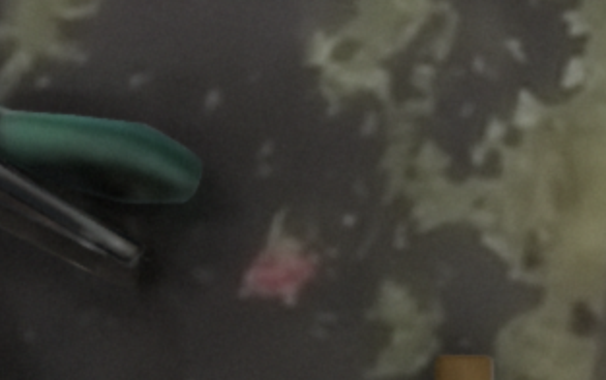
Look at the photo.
Tell me how far into the scene pixel column 99, row 258 sits, measured from the camera.
Answer: Around 158 mm
Tell me how far into the scene pixel column 107, row 138 sits, measured from the camera.
Answer: Around 148 mm
Tell me how far into the scene pixel column 59, row 128 sits, measured from the camera.
Answer: Around 150 mm
Tell me how far into the scene pixel column 39, row 132 sits, measured from the camera.
Answer: Around 151 mm
Tell me how far into the scene pixel column 105, row 142 sits, measured from the camera.
Answer: Around 147 mm
Tell me how far into the scene pixel column 90, row 183 sits, measured from the camera.
Answer: Around 150 mm
